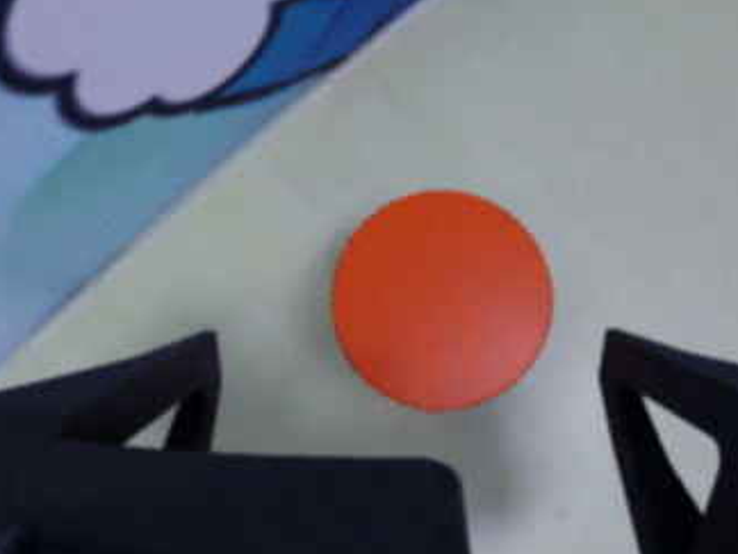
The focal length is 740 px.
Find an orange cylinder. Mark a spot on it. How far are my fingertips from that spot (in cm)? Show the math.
Where the fingertips would meet: at (411, 357), depth: about 16.5 cm
Orange cylinder: at (454, 270), depth: about 16.8 cm
Ahead = object depth - fingertip depth = 16.8 - 16.5 = 0.3 cm
Right of the fingertips: about 1.0 cm
Down from the fingertips: about -2.0 cm
Total distance = sqrt(ahead^2 + right^2 + down^2) = sqrt(0.3^2 + 1.0^2 + (-2.0)^2) = 2.3 cm
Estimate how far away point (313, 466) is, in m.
0.082
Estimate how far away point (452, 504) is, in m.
0.077
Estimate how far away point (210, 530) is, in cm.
7.4
